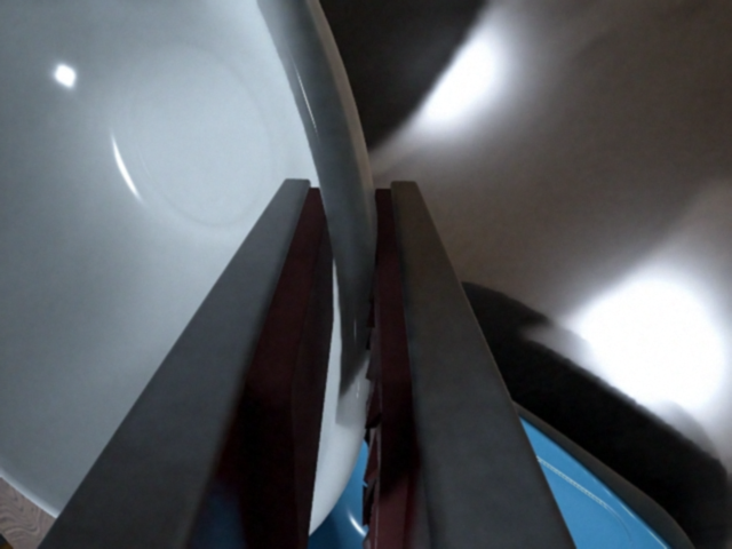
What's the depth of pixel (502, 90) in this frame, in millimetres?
127
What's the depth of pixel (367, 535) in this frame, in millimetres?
45
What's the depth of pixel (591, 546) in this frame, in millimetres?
165
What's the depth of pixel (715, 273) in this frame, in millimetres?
122
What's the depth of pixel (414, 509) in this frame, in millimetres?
32
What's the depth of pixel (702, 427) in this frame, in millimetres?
138
